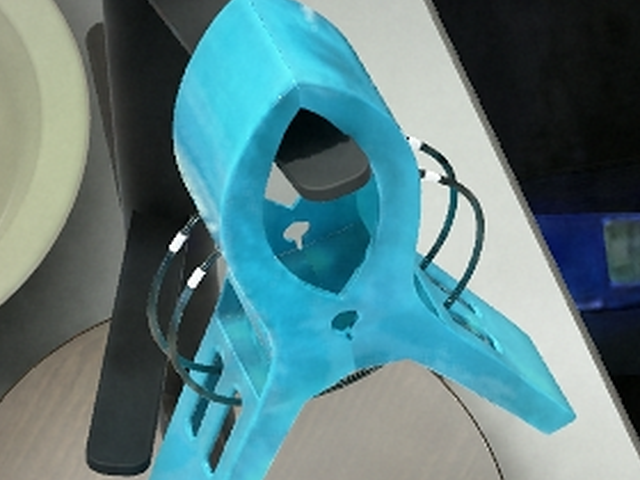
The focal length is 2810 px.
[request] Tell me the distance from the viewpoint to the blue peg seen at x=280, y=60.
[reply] 42.2 cm.
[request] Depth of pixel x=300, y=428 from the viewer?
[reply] 83.4 cm.
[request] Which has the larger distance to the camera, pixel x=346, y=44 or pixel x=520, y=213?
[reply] Pixel x=520, y=213.
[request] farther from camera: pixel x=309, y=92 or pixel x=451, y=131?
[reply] Pixel x=451, y=131.
